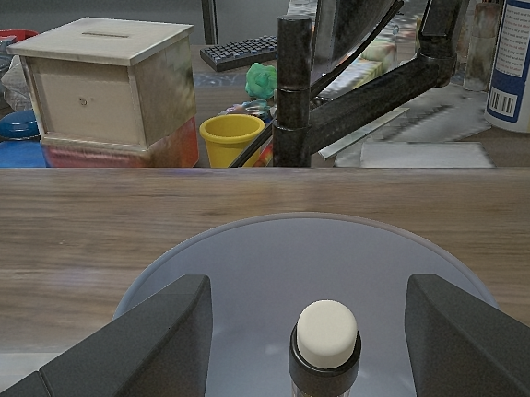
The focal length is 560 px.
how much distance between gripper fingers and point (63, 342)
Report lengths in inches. Around 12.2 inches.
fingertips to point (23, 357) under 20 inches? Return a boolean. True
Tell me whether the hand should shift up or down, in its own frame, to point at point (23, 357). Down.
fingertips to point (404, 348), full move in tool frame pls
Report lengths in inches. Right: 1.2 inches, down: 2.0 inches, forward: 2.3 inches.
